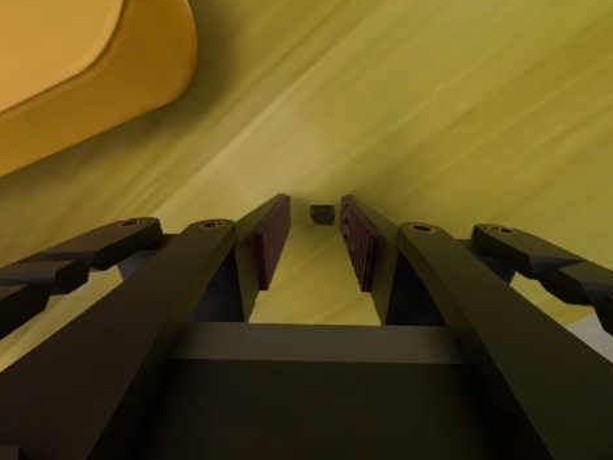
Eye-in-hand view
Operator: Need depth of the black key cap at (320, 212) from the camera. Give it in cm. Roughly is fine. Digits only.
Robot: 14
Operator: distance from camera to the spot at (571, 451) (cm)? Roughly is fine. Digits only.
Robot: 1
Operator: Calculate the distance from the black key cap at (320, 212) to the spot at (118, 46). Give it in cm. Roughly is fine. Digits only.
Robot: 12
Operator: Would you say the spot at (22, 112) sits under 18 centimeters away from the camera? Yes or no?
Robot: Yes
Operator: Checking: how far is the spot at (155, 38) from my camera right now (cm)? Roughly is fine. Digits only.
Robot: 9
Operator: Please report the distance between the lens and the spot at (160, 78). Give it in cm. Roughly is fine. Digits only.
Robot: 11
